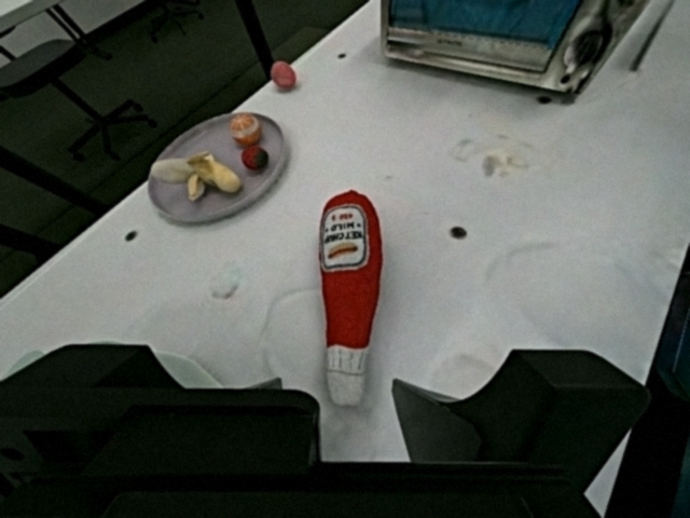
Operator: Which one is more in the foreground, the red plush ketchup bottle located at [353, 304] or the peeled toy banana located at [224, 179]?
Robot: Pretty sure it's the red plush ketchup bottle.
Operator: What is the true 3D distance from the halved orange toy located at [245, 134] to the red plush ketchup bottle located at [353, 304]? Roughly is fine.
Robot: Somewhere around 39 cm.
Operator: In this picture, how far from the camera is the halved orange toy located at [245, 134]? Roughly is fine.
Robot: The camera is 40 cm from the halved orange toy located at [245, 134].
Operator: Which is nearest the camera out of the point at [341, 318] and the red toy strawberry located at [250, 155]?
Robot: The point at [341, 318] is in front.
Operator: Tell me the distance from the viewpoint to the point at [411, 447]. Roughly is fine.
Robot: Around 11 cm.
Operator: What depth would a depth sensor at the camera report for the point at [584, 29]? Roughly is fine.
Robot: Its depth is about 29 cm.
